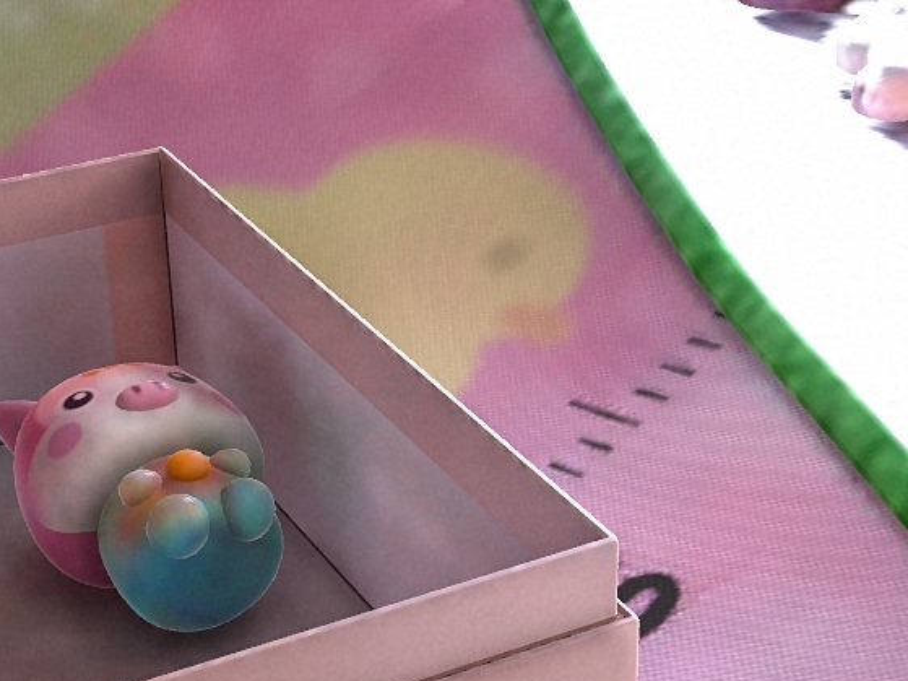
Checking: how far is the pig toy at pixel (91,496) from my camera right now? Reply in plain English. Answer: About 419 mm from the camera.
Can you estimate how wide the pig toy at pixel (91,496) actually is? Reply in plain English. Answer: That'd be about 50 mm.
